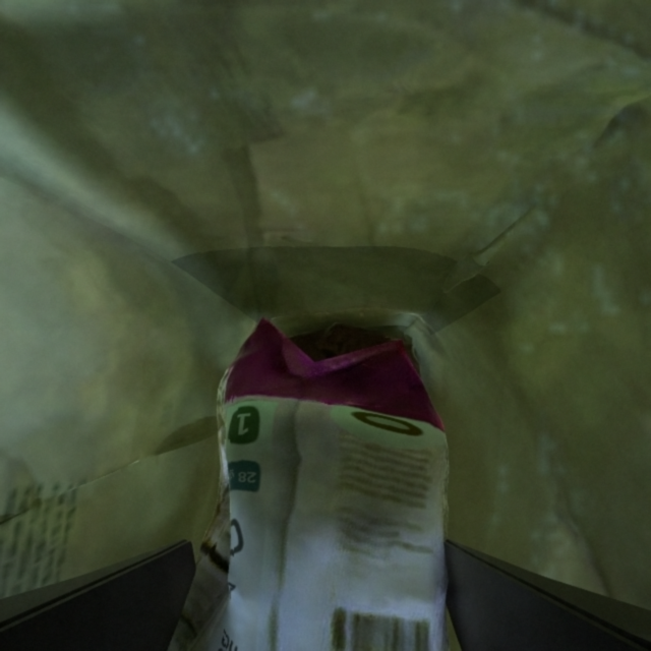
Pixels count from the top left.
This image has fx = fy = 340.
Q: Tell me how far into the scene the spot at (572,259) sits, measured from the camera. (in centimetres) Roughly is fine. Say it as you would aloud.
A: ten centimetres
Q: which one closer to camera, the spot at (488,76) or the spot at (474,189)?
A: the spot at (488,76)
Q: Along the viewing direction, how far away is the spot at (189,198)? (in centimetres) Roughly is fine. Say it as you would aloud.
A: ten centimetres
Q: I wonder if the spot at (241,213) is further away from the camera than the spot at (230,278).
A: no
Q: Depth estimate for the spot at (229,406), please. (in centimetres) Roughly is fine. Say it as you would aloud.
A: ten centimetres
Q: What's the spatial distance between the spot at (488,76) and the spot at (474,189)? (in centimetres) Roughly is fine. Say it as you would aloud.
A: four centimetres
